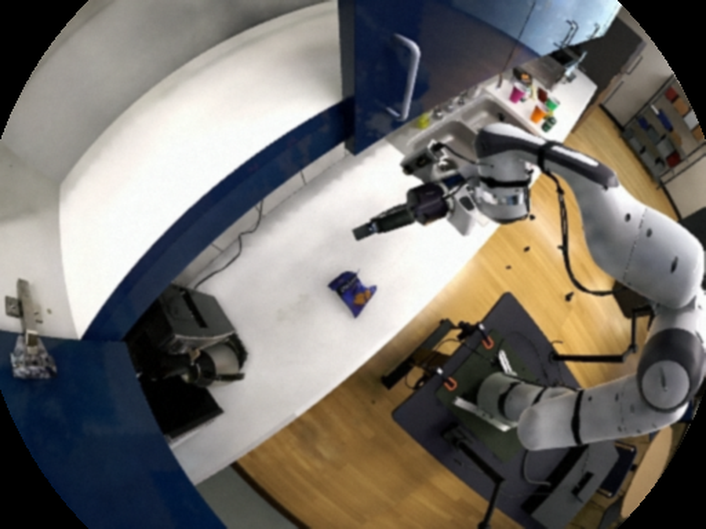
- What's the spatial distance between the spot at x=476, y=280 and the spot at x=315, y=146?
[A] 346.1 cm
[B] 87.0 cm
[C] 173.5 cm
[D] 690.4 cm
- [C] 173.5 cm
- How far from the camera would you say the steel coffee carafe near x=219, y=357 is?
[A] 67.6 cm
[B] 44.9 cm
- [A] 67.6 cm
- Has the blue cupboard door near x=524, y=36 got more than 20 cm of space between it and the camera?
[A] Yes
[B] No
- [A] Yes
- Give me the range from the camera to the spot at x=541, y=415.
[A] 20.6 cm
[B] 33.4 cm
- [B] 33.4 cm
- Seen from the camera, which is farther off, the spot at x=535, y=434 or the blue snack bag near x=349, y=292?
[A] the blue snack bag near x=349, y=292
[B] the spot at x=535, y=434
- [A] the blue snack bag near x=349, y=292
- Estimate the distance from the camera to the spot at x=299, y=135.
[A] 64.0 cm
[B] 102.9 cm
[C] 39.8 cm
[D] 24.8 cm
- [D] 24.8 cm
